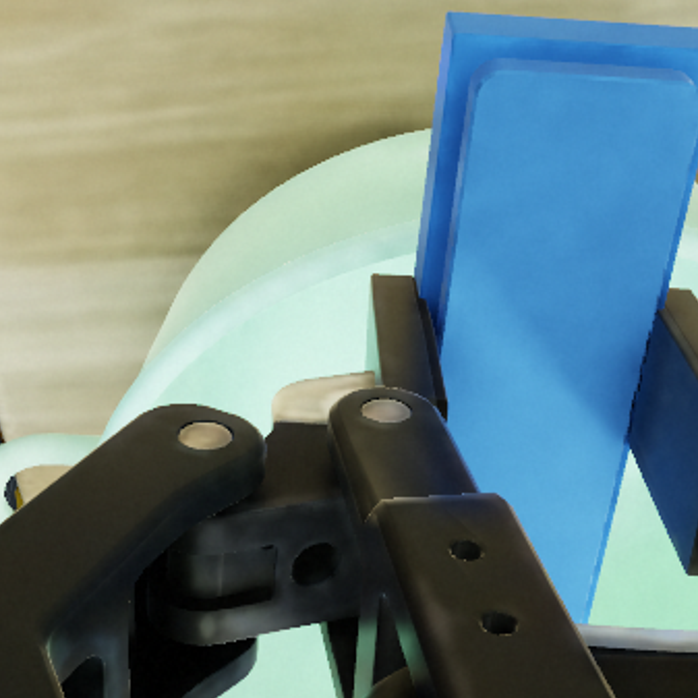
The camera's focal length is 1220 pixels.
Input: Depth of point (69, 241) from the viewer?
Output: Depth: 24.8 cm.
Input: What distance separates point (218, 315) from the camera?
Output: Its depth is about 19.3 cm.
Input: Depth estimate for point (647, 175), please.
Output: About 14.5 cm.
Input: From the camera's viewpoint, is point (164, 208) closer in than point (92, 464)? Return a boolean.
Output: false
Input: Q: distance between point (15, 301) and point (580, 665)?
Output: Around 19.5 cm.
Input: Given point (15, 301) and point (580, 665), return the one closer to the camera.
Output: I'd say point (580, 665).
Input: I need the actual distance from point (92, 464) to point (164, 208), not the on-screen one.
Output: Approximately 13.8 cm.
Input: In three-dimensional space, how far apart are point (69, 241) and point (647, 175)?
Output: Roughly 13.9 cm in a straight line.
